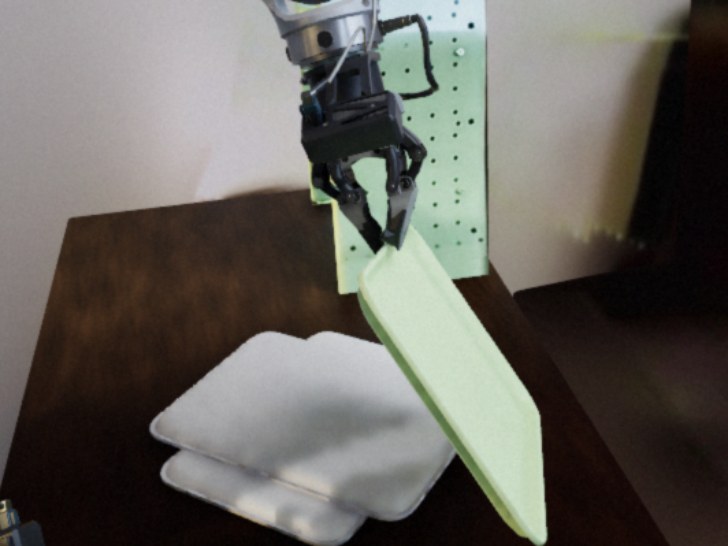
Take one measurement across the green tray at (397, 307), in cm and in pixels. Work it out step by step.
Real size ≈ 22.0 cm
Edge pixels: (376, 253), (544, 497)
Size in pixels = √((544 − 376)² + (497 − 253)²) = 296 px
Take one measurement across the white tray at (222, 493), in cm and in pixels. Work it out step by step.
Real size ≈ 4.3 cm
Edge pixels: (254, 521), (269, 480)
Size in pixels = √((269 − 254)² + (521 − 480)²) = 44 px
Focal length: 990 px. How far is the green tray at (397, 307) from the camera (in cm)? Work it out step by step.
Depth = focal length × real size ÷ size in pixels = 990 × 22.0 ÷ 296 = 73.6 cm
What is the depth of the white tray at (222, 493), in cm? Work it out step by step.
Depth = focal length × real size ÷ size in pixels = 990 × 4.3 ÷ 44 = 96.8 cm
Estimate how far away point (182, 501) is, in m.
0.941
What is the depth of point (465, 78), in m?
1.197
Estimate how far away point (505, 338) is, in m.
1.165
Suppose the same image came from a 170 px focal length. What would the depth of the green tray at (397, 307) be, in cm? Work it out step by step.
Depth = focal length × real size ÷ size in pixels = 170 × 22.0 ÷ 296 = 12.6 cm
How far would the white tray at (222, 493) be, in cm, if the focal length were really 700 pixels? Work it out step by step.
Depth = focal length × real size ÷ size in pixels = 700 × 4.3 ÷ 44 = 68.4 cm
